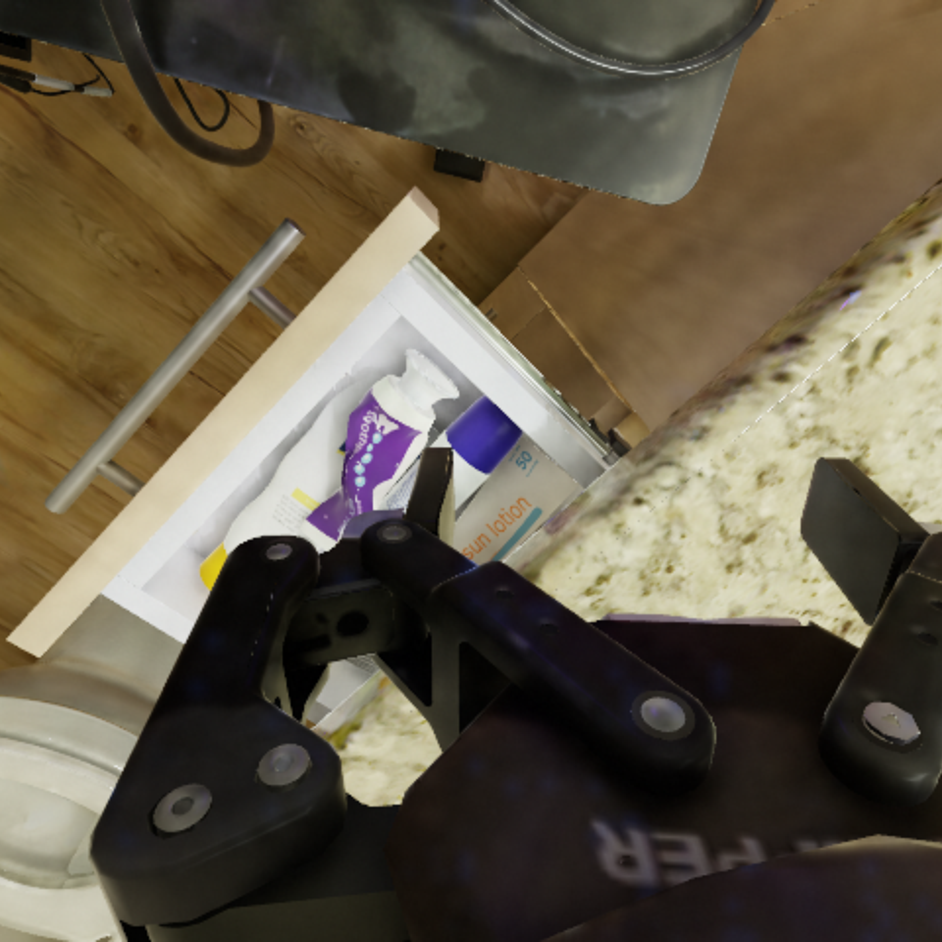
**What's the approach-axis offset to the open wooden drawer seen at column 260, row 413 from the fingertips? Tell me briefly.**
Still 12.0 cm.

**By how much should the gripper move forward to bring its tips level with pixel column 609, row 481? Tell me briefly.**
Approximately 11.7 cm.

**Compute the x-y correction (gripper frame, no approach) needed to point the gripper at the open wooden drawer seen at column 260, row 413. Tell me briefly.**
You'd move 14.3 cm to the left and 3.4 cm down.

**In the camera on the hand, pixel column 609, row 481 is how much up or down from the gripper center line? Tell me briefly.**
6.6 cm down relative to the gripper axis.

